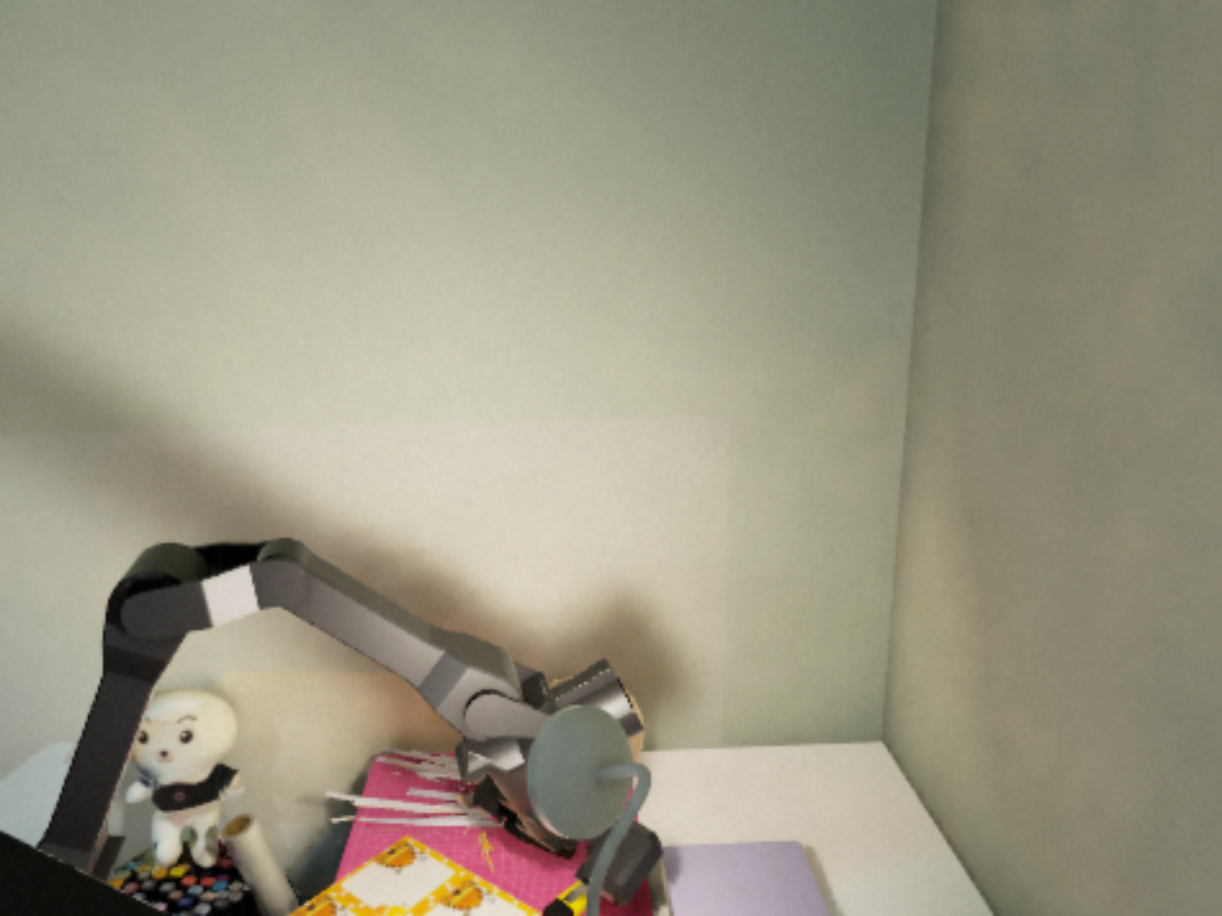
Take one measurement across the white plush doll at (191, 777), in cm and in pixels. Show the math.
True size ≈ 11.4 cm
Endpoints: (139, 777), (241, 777)
Apparent size = 241 − 139 = 102 px
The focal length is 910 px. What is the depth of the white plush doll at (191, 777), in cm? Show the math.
Distance = focal length × true size / apparent size = 910 × 11.4 / 102 = 101.7 cm
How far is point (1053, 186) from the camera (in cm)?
72.0
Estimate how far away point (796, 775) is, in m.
1.04
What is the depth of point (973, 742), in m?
0.89
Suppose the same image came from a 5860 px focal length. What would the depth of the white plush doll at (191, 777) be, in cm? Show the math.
Distance = focal length × true size / apparent size = 5860 × 11.4 / 102 = 654.9 cm
